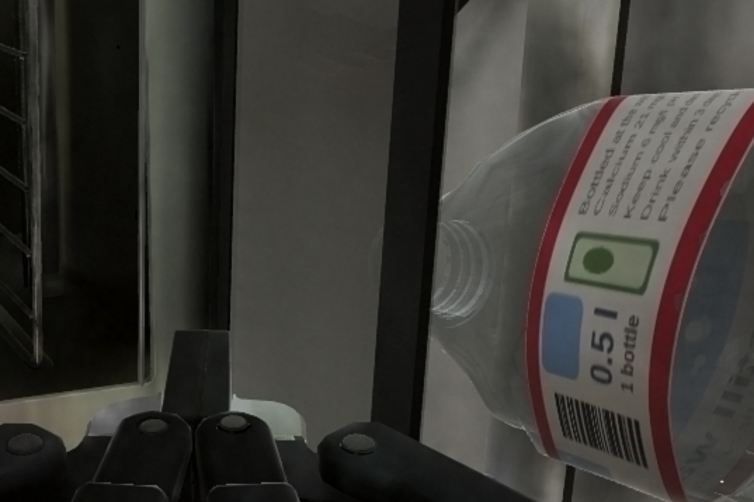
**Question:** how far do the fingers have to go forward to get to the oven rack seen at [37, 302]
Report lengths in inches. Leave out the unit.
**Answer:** 6.7

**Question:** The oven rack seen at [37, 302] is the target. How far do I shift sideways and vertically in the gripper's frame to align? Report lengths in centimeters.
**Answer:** left: 6.7; down: 5.5

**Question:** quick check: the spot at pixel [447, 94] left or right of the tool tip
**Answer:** right

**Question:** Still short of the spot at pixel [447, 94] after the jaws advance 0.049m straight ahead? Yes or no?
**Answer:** no

